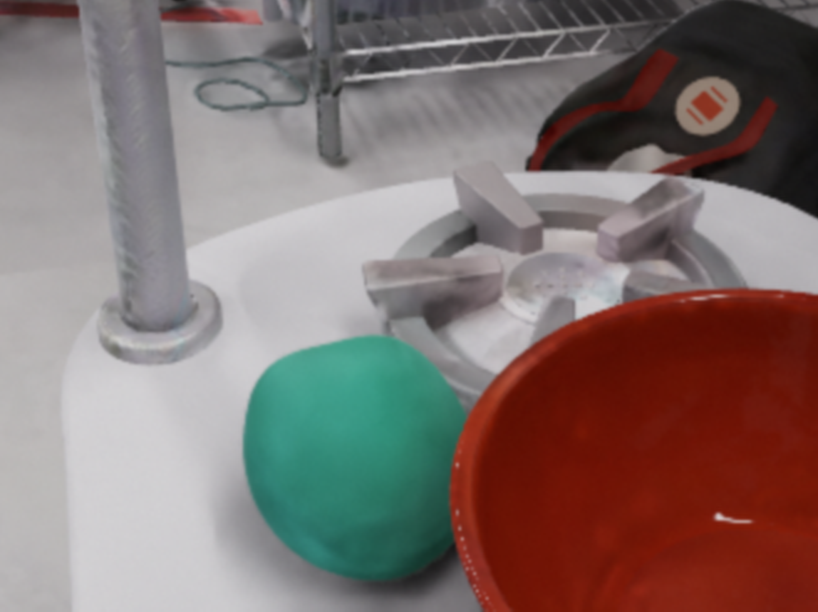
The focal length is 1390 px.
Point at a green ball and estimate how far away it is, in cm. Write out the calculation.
Location: (360, 462)
Opposite edges: (338, 577), (362, 334)
Size in the image = √((362 - 338)² + (577 - 334)²) = 244 px
Physical size ≈ 6.6 cm
Distance = focal length · physical size / size in the image = 1390 · 6.6 / 244 = 37.6 cm
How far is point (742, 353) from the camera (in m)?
0.380
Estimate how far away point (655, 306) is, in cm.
37.6
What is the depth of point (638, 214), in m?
0.509
